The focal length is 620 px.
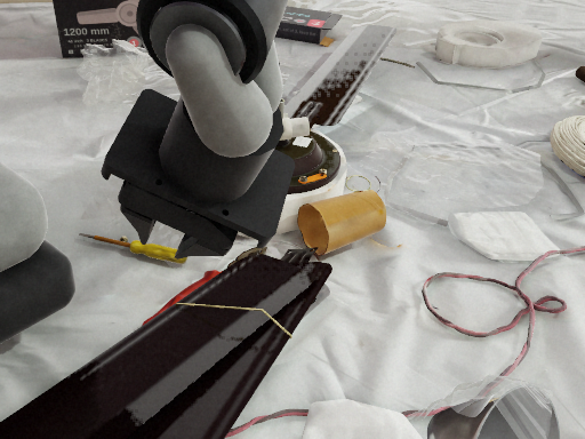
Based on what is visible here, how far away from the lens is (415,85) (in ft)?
4.345

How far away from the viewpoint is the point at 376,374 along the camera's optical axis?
660 millimetres

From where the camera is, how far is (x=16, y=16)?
1.486 meters

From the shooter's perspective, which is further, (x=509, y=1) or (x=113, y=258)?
(x=509, y=1)

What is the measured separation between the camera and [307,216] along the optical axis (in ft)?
2.788

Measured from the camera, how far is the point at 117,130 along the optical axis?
1.051 metres

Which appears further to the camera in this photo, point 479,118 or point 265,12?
point 479,118

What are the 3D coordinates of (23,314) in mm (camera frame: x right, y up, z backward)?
(-252, -89, -584)

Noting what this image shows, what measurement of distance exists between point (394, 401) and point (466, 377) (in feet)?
0.296

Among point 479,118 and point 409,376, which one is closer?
point 409,376

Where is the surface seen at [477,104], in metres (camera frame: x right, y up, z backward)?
(0.375, 0.233, -1.266)

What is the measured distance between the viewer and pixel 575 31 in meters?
1.727

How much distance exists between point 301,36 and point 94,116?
0.591 m

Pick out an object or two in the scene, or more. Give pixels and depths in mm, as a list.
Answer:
- crumpled clear plastic film [106,66]: 1096 mm
- clear plastic packaging [467,181]: 955 mm
- brown cardboard tube [328,224]: 778 mm
- reddish wire [511,367]: 657 mm

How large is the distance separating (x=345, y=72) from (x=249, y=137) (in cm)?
89.5

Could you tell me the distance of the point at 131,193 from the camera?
0.343m

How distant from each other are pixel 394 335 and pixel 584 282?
0.289 metres

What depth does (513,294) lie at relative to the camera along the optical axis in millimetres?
786
